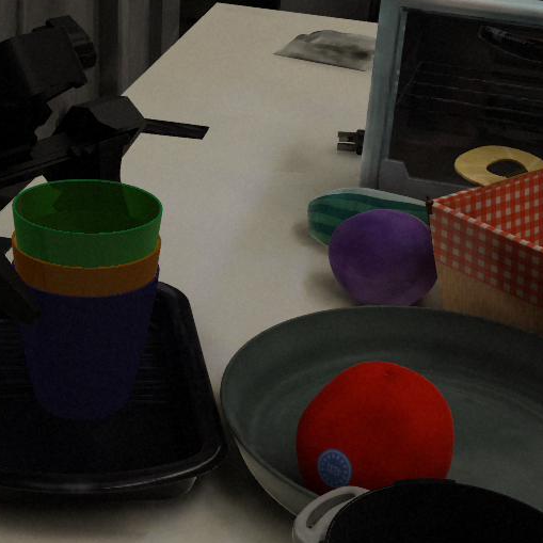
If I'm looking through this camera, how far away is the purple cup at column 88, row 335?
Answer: Approximately 65.2 centimeters
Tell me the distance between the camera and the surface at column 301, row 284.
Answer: Approximately 95.1 centimeters
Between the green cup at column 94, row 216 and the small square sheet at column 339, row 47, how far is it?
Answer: Approximately 87.5 centimeters
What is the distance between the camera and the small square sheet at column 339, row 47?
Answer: Approximately 152.4 centimeters
